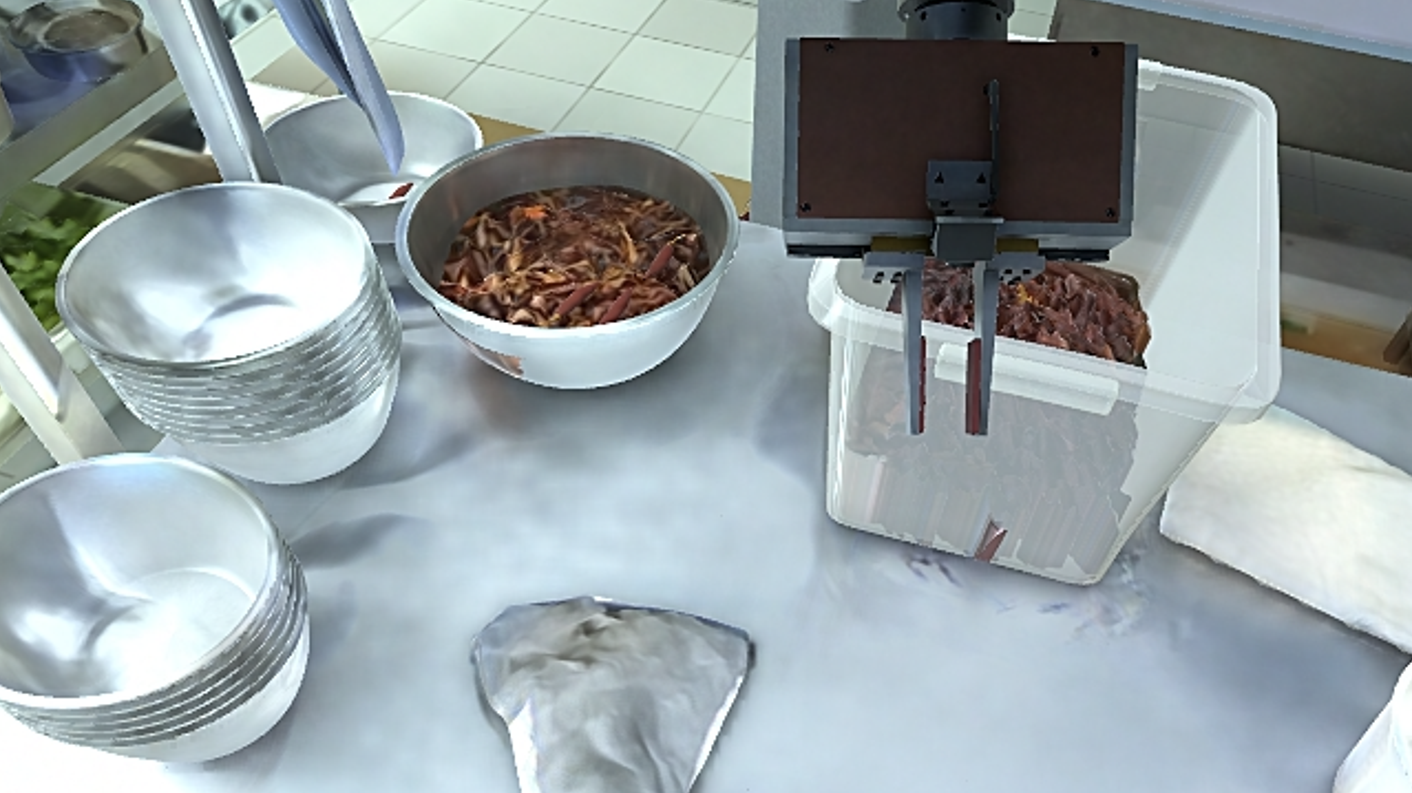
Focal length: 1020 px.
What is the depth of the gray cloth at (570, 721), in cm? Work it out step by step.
Real span ≈ 13.3 cm
Edges: (483, 687), (697, 772)
Apparent span = sqrt((697 - 483)^2 + (772 - 687)^2) = 230 px
Distance from the camera = focal length * real span / apparent span = 1020 * 13.3 / 230 = 59.0 cm
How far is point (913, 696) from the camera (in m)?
0.604
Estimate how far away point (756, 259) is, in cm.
85.8
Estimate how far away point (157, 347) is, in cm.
61.7
